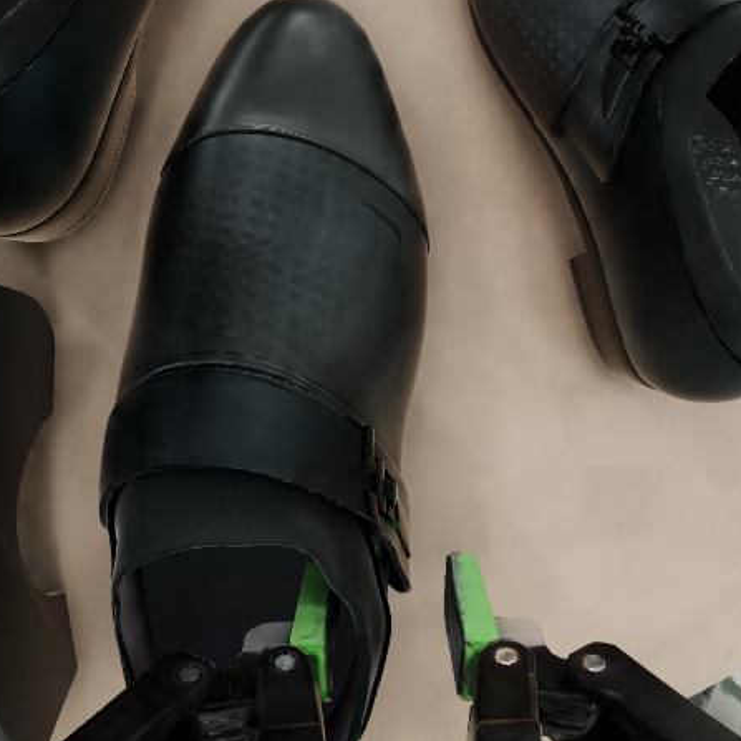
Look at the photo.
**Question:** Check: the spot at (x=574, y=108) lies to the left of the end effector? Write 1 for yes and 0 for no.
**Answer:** 0

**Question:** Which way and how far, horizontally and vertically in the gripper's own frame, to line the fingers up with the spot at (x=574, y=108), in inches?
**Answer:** 2.4 to the right, 5.6 up

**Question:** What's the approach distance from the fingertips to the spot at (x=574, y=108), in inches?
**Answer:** 1.5

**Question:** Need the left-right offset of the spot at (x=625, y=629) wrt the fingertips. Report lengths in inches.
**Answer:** 5.0 to the right

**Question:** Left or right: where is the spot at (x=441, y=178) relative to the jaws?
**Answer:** right

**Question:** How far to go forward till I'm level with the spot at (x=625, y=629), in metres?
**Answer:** 0.064

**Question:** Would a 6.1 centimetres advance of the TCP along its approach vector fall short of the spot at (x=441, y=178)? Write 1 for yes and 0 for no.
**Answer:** 1

